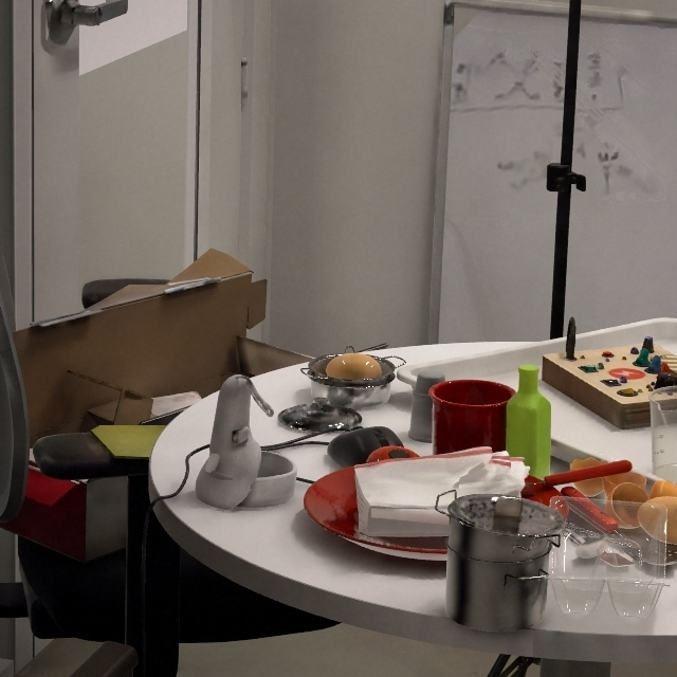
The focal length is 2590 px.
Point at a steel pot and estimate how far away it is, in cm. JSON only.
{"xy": [468, 592], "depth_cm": 227.4}
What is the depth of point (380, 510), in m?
2.402
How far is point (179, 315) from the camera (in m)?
3.303
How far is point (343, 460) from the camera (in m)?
2.665
